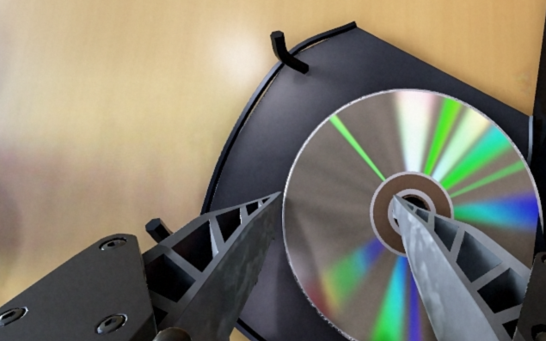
the spot at 201,86 z distance from camera ... 15cm
farthest of the spot at 193,150 and the spot at 507,168 ... the spot at 193,150
sensor-to-spot at 460,143 distance ... 11cm
depth at the spot at 482,194 ... 10cm
viewer distance to the spot at 166,97 ... 16cm
